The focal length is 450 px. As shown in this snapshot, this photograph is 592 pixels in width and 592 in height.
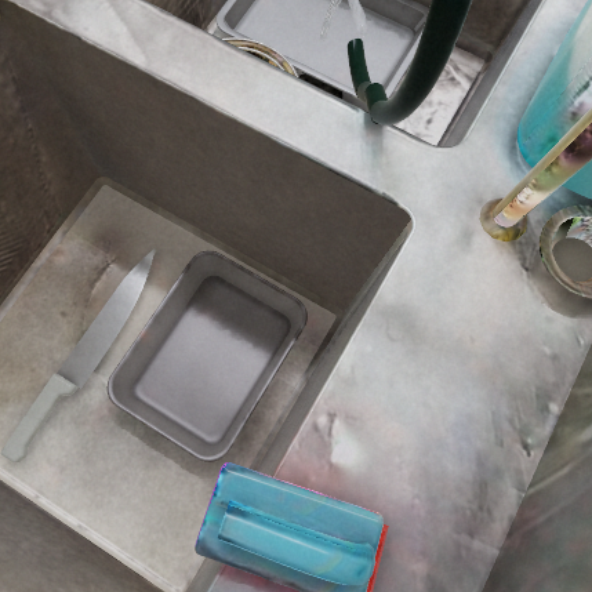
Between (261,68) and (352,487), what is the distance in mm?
363

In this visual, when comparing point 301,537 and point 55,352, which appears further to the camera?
point 55,352

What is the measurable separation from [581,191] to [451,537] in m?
0.289

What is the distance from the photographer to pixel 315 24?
80.4 centimetres

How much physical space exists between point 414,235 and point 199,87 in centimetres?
22.9

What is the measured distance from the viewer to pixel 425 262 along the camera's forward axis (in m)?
0.373

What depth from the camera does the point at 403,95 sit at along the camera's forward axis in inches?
11.49

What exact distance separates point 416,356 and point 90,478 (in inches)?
18.60

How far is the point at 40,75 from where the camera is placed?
1.667ft

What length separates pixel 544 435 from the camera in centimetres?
33.7

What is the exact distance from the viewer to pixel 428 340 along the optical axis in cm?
35.3

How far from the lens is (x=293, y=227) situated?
51.6 centimetres

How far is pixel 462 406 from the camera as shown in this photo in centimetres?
33.9

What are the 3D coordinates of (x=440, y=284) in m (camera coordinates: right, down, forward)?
(0.114, -0.007, 0.368)

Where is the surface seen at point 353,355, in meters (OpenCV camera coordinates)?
(0.043, 0.046, 0.345)

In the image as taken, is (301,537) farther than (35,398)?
No
